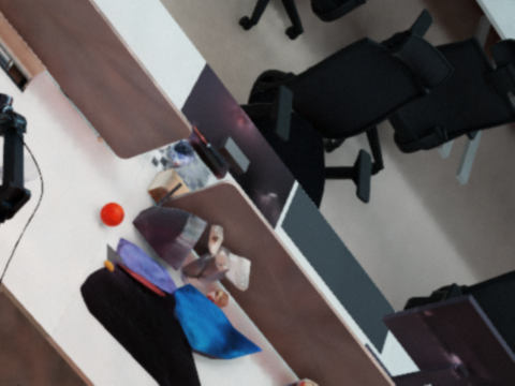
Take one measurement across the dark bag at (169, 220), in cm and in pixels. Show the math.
Physical size: about 19.5 cm
Endpoints: (156, 203), (192, 248)
Apparent size = sqrt((192 - 156)^2 + (248 - 203)^2) = 58 px
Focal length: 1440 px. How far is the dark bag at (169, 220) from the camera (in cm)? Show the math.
Distance = focal length * physical size / apparent size = 1440 * 19.5 / 58 = 484.1 cm
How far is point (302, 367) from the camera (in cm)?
508.1
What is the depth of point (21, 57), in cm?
452.2
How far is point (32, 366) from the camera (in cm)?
523.7
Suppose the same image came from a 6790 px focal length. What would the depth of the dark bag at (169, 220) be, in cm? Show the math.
Distance = focal length * physical size / apparent size = 6790 * 19.5 / 58 = 2282.8 cm
